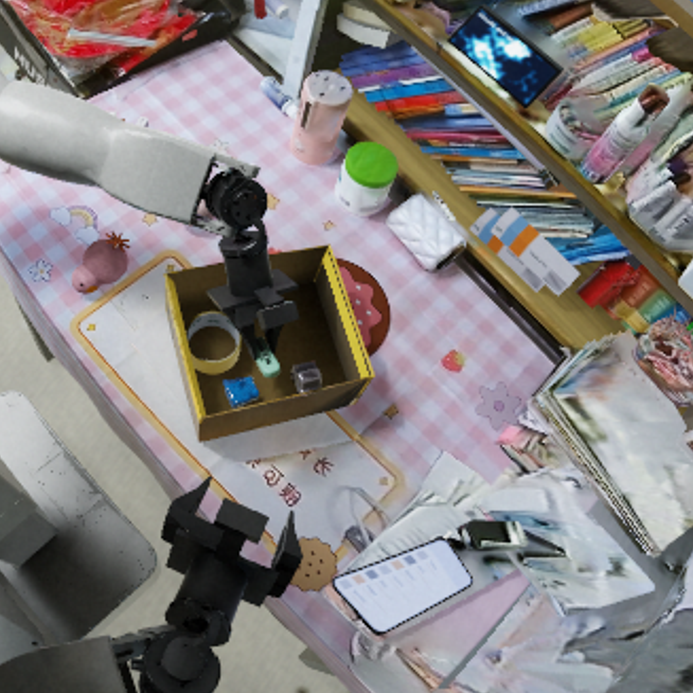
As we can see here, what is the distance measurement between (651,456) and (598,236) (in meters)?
0.35

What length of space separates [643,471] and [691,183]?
447 mm

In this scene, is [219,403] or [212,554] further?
[219,403]

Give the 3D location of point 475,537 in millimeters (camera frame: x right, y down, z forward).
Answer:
(168, 253, 868)

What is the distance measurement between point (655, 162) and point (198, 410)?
2.158 feet

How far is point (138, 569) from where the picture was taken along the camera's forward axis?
1.26 m

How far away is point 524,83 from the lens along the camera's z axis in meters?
0.86

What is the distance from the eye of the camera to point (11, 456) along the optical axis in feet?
4.23

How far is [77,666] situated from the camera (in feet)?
1.60

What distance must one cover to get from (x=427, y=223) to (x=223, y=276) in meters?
0.36

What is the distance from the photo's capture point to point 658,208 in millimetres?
800

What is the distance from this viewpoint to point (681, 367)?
95.7 cm

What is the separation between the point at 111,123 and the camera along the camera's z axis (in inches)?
28.98

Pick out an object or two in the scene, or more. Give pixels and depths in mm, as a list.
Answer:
- black smartphone (407,575): 888 mm

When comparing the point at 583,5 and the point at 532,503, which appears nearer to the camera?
the point at 583,5

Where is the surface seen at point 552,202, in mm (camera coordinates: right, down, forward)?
(320, -224, 1016)

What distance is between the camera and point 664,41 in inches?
26.38

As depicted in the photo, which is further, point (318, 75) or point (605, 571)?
point (318, 75)
